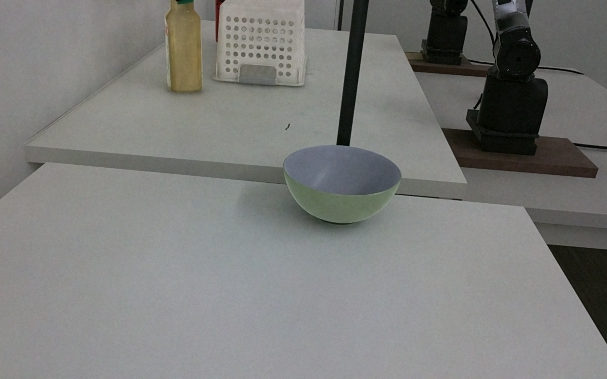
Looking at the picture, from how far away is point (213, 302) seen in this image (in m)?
0.455

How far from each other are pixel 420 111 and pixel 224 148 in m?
0.397

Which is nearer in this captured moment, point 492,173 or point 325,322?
point 325,322

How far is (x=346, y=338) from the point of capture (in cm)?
42.7

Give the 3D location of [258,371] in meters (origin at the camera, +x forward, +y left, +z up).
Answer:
(0.391, 0.033, -0.134)

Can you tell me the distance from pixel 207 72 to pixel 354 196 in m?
0.672

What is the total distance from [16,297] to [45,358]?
8.4cm

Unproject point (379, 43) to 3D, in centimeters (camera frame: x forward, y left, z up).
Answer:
(147.8, -21.2, 40.7)

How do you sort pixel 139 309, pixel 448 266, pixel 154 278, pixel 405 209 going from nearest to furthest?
pixel 139 309 < pixel 154 278 < pixel 448 266 < pixel 405 209

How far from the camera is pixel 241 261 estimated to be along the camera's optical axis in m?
0.511

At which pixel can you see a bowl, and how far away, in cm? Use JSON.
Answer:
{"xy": [345, 183], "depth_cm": 64.1}

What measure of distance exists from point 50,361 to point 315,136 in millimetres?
524

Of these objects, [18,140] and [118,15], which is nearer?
[18,140]

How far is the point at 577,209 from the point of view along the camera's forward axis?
0.748 meters

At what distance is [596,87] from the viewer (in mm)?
1362

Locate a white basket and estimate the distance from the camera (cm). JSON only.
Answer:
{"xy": [229, 35], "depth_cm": 119.0}

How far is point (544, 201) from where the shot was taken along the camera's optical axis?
765 millimetres

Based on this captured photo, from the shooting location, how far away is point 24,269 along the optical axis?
0.479 metres

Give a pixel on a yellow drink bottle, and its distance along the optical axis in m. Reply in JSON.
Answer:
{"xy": [183, 48], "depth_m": 0.931}

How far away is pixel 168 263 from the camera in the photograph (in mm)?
502
